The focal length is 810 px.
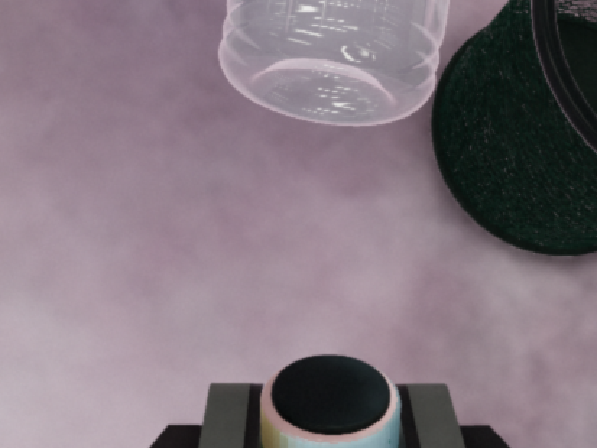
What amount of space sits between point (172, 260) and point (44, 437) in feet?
0.211

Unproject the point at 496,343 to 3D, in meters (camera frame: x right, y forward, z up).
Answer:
(0.063, 0.260, -0.038)

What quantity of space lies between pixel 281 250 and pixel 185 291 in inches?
1.28

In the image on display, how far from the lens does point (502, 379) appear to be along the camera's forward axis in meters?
0.258

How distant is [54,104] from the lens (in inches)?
10.19

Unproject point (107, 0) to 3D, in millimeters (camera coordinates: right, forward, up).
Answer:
(-63, 267, 73)

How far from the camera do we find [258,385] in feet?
0.333

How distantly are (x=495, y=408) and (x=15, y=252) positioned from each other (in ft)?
0.515

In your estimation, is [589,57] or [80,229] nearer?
[80,229]

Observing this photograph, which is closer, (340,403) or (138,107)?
(340,403)

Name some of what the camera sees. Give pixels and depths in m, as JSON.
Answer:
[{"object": "black pen holder", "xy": [577, 113], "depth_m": 0.173}]

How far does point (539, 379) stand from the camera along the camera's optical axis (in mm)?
259

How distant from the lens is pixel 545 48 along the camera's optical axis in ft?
0.575

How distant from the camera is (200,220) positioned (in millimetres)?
257

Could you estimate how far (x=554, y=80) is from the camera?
0.573ft

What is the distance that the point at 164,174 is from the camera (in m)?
0.259
